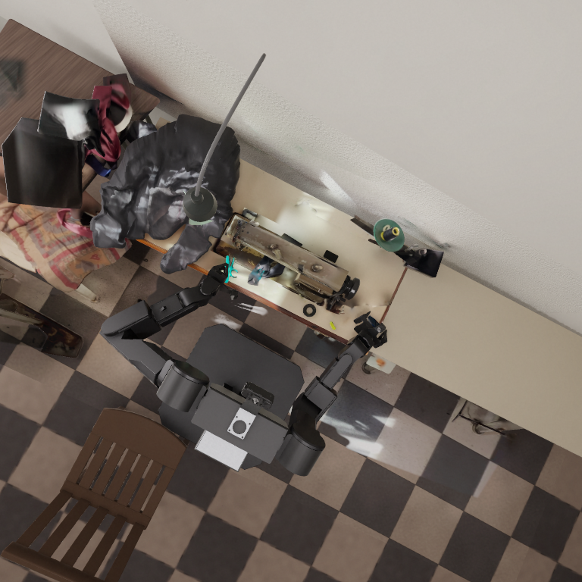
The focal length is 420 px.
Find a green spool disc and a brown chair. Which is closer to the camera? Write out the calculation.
Green spool disc: pixel (385, 222), depth ≈ 170.1 cm
Brown chair: pixel (158, 446), depth ≈ 198.8 cm
Compare the depths: 170.1 < 198.8
Answer: green spool disc
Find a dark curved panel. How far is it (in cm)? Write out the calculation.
Location: (46, 168)
Opposite edges: (3, 160), (84, 165)
Size in pixels = √((84 − 3)² + (165 − 160)²) = 81 px
Real size ≈ 29.5 cm
Distance from the camera = focal length × real size / size in pixels = 420 × 29.5 / 81 = 153.0 cm
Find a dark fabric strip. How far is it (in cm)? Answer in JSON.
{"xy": [255, 275], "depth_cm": 172.7}
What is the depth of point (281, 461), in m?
1.253
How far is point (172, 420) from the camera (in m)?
2.192
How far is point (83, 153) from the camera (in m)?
1.636
